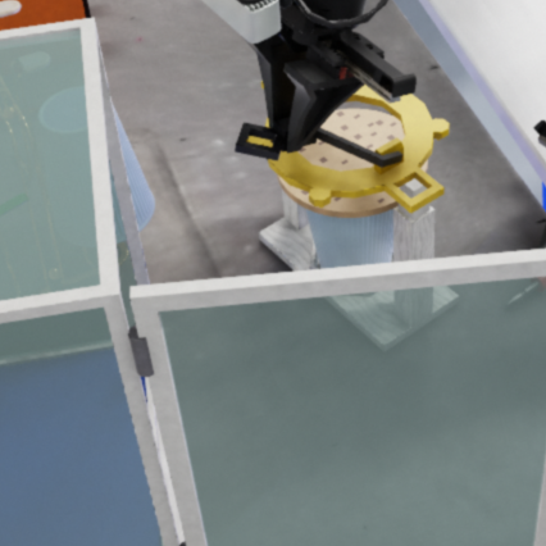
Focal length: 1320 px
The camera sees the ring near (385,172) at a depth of 86.5 centimetres.
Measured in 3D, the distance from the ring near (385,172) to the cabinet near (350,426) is 20.5 centimetres.
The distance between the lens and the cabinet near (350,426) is 73.0 centimetres.
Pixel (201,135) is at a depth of 118.0 centimetres.
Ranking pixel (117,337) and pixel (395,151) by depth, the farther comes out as pixel (395,151).
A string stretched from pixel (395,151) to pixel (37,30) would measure 23.9 centimetres.
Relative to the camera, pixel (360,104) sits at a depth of 119.3 centimetres.
